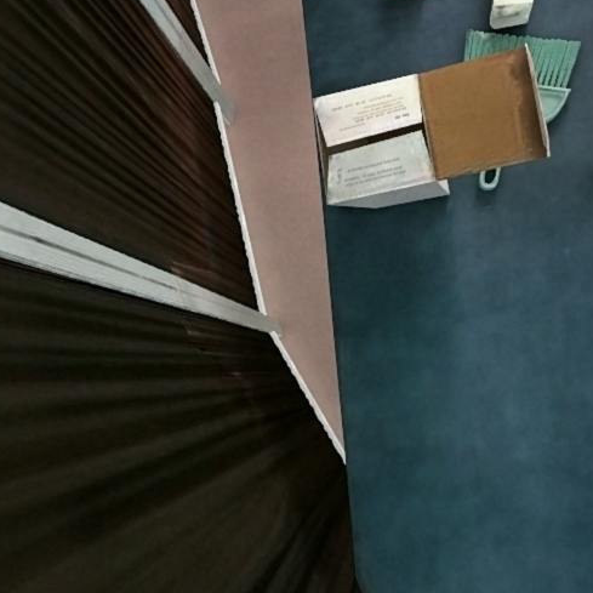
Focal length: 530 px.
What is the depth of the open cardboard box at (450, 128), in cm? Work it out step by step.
True size ≈ 19.9 cm
Endpoints: (321, 161), (541, 105)
Size in the image = √((541 - 321)² + (161 - 105)²) = 227 px
Distance from the camera = focal length × true size / size in the image = 530 × 19.9 / 227 = 46.5 cm
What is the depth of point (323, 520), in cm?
78.9
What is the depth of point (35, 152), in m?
0.531
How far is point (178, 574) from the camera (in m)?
0.396
